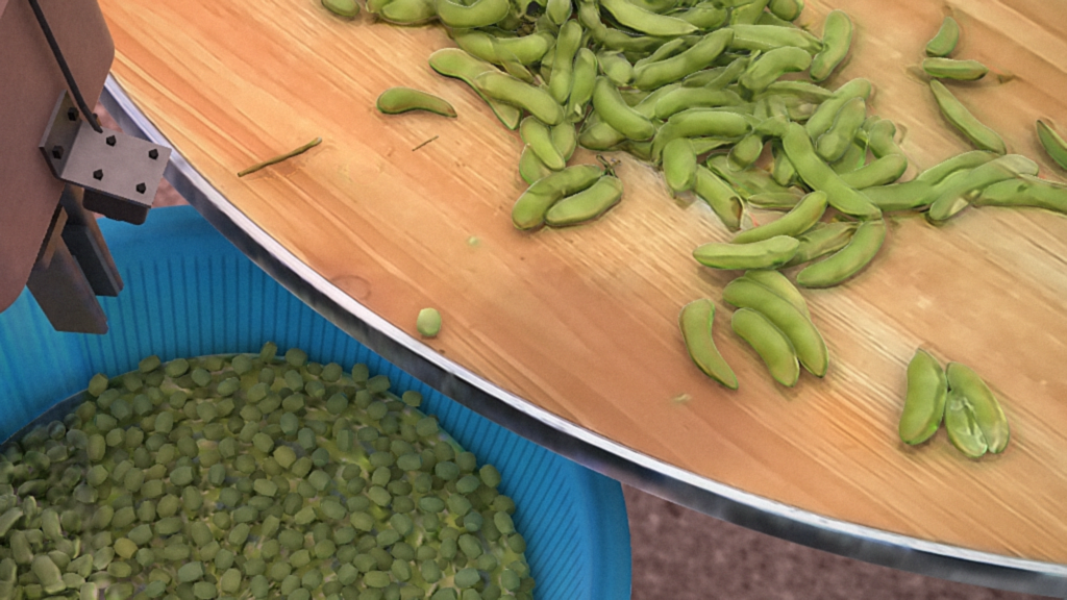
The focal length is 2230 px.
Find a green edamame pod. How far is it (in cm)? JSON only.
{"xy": [530, 101], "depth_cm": 103.8}
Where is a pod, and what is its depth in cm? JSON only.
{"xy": [481, 13], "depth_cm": 106.0}
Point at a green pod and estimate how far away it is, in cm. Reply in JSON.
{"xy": [931, 404], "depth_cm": 95.6}
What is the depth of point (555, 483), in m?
1.18
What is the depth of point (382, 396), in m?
1.27
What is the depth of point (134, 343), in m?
1.27
